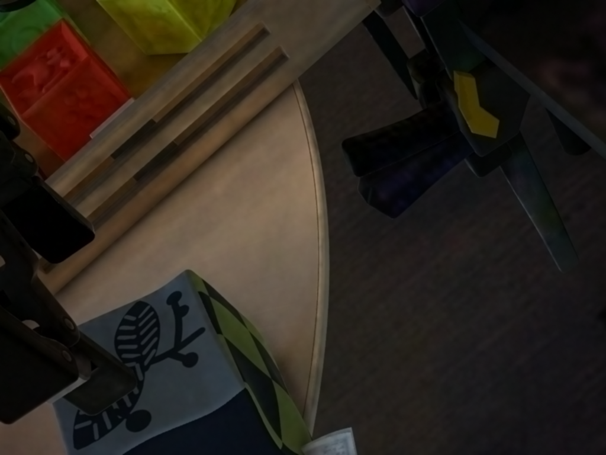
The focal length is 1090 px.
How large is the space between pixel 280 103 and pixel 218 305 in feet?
0.587

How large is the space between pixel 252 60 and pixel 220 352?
210 mm

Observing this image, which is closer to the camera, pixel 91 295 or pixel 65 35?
pixel 91 295

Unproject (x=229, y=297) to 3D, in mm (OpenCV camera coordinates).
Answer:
(-36, 34, 540)

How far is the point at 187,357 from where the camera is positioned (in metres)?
0.427

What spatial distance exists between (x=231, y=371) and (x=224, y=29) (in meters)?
0.218

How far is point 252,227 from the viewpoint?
1.831ft

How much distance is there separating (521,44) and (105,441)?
1.051 feet

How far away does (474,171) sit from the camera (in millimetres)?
707

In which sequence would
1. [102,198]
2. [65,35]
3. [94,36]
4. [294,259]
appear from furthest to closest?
[94,36] → [65,35] → [102,198] → [294,259]

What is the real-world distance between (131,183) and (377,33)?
0.371m

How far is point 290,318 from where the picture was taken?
1.683ft

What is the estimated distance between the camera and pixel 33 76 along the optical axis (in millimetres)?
629

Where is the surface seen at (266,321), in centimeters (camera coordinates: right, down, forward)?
(-1.8, 4.5, 51.9)

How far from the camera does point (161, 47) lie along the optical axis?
666 mm

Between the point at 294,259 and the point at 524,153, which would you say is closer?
the point at 294,259

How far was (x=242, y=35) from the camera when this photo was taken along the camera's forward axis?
1.873 feet

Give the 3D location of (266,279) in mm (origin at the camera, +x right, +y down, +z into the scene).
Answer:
(-18, 25, 534)

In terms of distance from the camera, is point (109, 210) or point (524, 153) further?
point (524, 153)

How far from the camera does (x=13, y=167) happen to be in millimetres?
393

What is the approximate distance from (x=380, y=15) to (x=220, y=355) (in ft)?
0.946

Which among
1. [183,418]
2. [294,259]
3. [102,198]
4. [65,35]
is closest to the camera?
[183,418]

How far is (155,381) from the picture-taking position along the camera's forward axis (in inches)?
16.73
